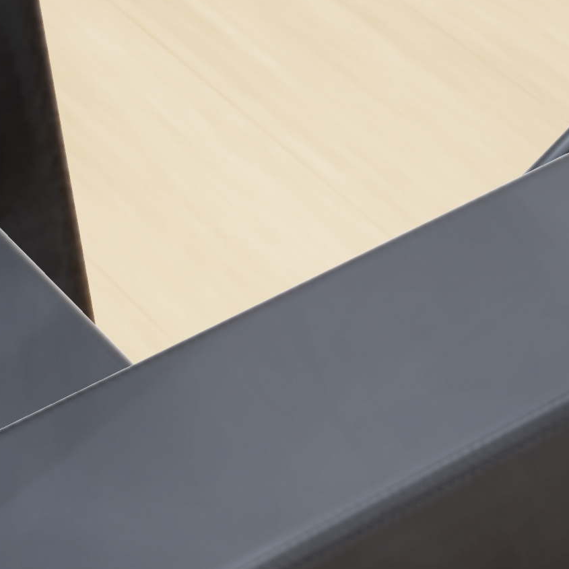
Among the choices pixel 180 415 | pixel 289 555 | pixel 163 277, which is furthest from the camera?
pixel 163 277

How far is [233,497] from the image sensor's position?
1.412 feet

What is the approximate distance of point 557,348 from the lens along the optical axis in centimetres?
45.3

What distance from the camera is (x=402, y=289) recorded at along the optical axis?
1.538ft

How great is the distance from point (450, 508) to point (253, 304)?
132.8cm

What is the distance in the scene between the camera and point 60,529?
0.428 meters

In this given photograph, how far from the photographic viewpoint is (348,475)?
1.418 ft

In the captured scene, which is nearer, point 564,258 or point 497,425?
point 497,425

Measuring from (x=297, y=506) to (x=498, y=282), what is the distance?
0.219ft

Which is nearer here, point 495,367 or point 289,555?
point 289,555

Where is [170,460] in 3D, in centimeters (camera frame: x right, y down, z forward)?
(-2.0, 3.0, 43.9)

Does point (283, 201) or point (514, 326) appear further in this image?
point (283, 201)

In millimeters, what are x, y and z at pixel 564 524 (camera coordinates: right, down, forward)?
(50, 43, 458)

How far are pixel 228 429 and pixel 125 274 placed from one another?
4.464 ft

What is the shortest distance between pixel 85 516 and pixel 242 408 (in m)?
0.036

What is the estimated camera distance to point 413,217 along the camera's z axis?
182.3 centimetres

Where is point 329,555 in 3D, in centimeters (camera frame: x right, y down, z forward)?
(0.8, 4.5, 42.4)

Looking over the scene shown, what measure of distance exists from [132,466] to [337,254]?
136.1 centimetres

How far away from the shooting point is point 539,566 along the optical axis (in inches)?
18.12

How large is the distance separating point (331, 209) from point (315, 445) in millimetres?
1402

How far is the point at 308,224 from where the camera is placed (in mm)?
1826

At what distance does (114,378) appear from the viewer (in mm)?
457

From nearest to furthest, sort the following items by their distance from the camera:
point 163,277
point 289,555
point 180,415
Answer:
point 289,555 → point 180,415 → point 163,277
